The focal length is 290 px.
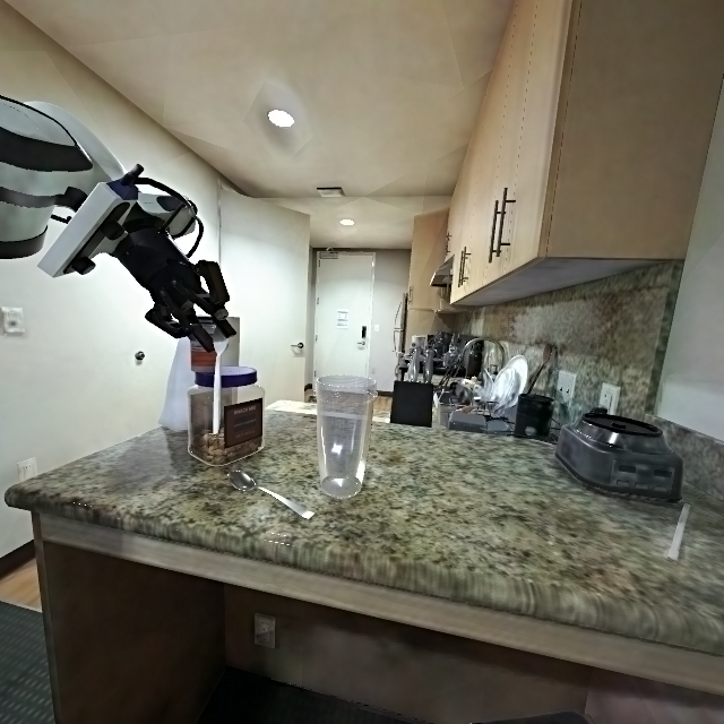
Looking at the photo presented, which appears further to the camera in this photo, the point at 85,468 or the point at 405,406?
the point at 405,406

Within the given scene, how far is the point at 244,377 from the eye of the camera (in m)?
0.55

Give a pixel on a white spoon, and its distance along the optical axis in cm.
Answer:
[218,343], 43.6 cm

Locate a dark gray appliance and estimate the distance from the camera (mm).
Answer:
[587, 444], 545 mm

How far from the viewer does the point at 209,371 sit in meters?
0.55

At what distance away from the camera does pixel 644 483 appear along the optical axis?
0.50m

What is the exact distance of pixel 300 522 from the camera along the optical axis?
1.330 ft

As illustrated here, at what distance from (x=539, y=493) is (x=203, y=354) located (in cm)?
66.3

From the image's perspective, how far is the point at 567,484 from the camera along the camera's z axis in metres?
0.55

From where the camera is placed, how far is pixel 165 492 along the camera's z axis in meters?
0.45

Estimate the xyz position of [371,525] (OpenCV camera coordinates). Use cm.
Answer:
(1.4, 23.3, 40.7)

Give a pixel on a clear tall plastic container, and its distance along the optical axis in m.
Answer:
(346, 431), 0.433 m

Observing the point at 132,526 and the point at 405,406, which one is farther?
the point at 405,406

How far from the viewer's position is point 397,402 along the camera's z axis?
902mm

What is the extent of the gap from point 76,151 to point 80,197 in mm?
50

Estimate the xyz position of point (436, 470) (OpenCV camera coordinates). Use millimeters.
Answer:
(149, 217, 575)

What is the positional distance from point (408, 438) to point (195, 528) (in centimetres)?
48.5

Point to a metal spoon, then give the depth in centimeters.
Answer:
[243,484], 48.2 centimeters

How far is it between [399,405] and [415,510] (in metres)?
0.46

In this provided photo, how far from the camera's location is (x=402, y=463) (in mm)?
595

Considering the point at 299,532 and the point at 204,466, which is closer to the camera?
the point at 299,532
